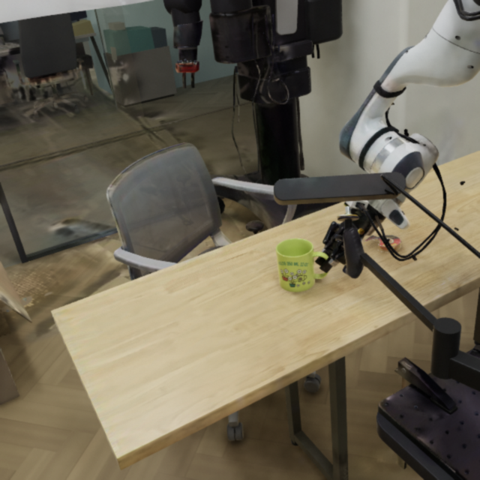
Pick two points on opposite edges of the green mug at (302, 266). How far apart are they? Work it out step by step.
Physical size ≈ 12.4 cm
Opposite edges: (302, 238), (302, 291)
Apparent size = 291 - 238 = 53 px
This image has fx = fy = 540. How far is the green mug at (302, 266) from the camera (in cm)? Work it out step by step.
Depth = focal length · physical size / apparent size = 540 · 12.4 / 53 = 126.3 cm
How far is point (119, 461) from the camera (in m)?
0.90
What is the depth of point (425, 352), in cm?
200.5
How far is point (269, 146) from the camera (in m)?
2.64
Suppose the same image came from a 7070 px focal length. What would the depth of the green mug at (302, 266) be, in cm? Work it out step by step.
Depth = focal length · physical size / apparent size = 7070 · 12.4 / 53 = 1654.1 cm
